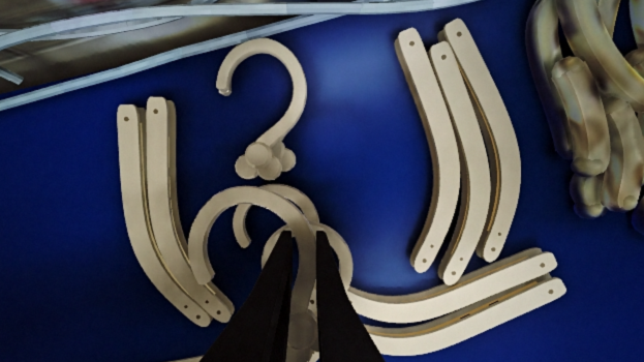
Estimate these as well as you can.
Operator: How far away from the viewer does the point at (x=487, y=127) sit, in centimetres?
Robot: 15.7
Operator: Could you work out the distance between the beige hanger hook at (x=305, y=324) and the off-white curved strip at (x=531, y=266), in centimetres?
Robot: 12.7
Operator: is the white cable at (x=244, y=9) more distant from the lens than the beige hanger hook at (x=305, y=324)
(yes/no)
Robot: yes
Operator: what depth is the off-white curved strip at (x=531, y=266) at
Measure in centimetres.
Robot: 15.4
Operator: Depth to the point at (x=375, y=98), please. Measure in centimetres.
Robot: 15.9
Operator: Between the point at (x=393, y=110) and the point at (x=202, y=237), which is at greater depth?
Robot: point at (x=393, y=110)
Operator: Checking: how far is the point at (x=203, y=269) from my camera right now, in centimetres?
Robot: 10.6
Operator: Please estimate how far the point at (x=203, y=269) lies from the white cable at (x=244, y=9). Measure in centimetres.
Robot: 12.1
